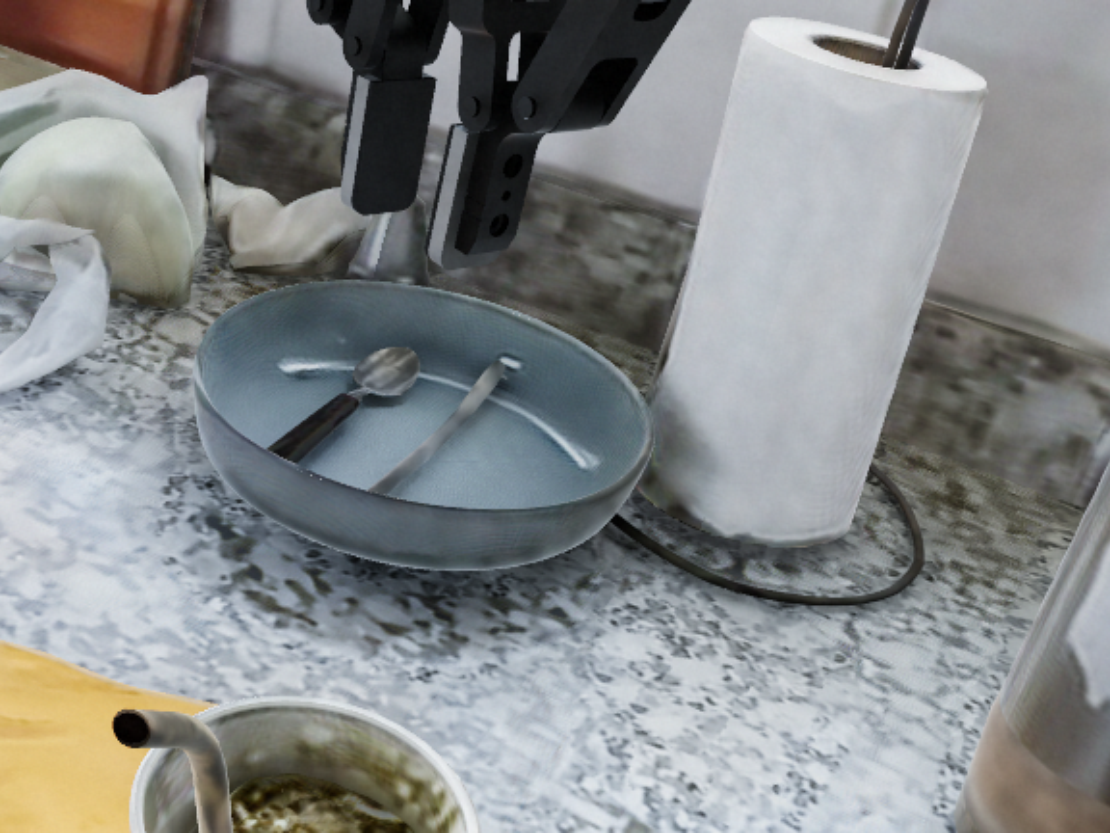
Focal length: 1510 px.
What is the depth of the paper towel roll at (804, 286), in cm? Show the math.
Physical size ≈ 20.5 cm
Opposite edges: (735, 541), (873, 34)
Apparent size = √((873 - 735)² + (541 - 34)²) = 525 px
Depth = focal length · physical size / apparent size = 1510 · 20.5 / 525 = 59.0 cm
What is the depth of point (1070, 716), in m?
0.434
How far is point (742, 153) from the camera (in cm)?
56.6
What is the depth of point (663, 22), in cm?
34.0
